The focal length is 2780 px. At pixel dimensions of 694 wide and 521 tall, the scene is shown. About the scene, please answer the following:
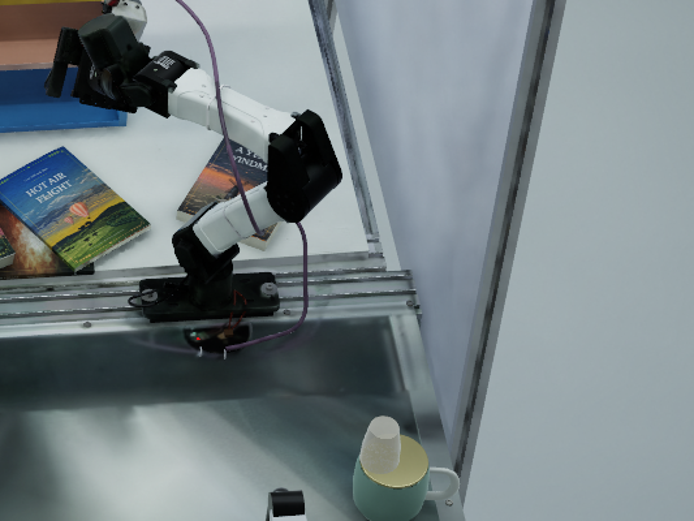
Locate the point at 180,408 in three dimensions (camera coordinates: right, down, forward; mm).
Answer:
(-236, 209, 3940)

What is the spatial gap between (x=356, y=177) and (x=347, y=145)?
7.2 cm

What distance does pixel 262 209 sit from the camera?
383.0 centimetres

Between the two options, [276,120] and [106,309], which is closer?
[276,120]

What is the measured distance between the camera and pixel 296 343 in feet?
13.267

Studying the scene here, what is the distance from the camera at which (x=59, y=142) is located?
4282 millimetres

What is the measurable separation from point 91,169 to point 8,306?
307 mm

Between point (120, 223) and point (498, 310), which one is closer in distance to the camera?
point (498, 310)

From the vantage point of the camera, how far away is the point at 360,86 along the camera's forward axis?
4481 mm

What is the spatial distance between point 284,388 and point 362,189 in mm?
446

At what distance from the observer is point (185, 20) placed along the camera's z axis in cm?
449.8

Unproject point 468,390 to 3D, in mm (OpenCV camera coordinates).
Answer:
(170, 182, 3909)

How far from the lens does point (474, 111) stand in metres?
3.704

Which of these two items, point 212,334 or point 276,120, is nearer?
point 276,120

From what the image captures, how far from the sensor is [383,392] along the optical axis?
3995mm

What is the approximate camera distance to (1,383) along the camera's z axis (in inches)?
155.15

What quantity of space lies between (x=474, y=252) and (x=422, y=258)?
13.36 inches
